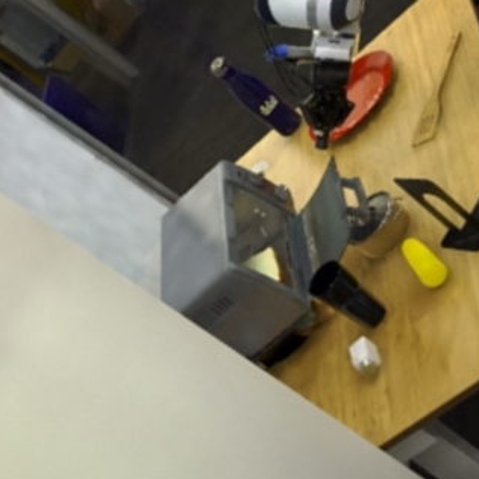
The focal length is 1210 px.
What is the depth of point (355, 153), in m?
2.595
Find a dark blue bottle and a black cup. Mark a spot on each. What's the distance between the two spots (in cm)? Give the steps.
Dark blue bottle: at (272, 109), depth ≈ 286.6 cm
Black cup: at (352, 302), depth ≈ 211.3 cm
Gap across the image ≈ 40.4 cm
Depth gap = 286.6 - 211.3 = 75.3 cm
Distance = √(gap across the image² + depth gap²) = √(40.4² + 75.3²) = 85.5 cm
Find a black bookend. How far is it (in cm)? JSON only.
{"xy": [464, 238], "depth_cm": 208.5}
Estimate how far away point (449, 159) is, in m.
2.278
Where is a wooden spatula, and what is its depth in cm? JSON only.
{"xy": [428, 131], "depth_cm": 239.3}
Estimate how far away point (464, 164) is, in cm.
222.7
